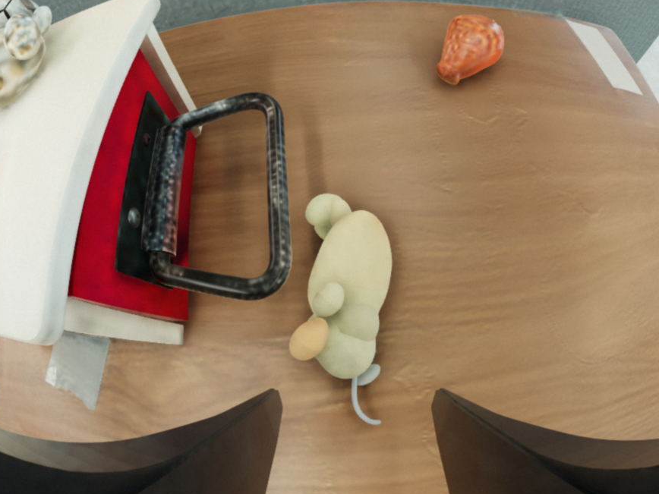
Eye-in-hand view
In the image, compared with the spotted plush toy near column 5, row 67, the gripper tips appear lower.
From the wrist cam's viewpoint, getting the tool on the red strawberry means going up.
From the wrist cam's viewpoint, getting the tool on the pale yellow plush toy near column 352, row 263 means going up.
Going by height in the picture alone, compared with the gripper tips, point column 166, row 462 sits lower.
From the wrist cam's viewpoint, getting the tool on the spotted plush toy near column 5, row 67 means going up.
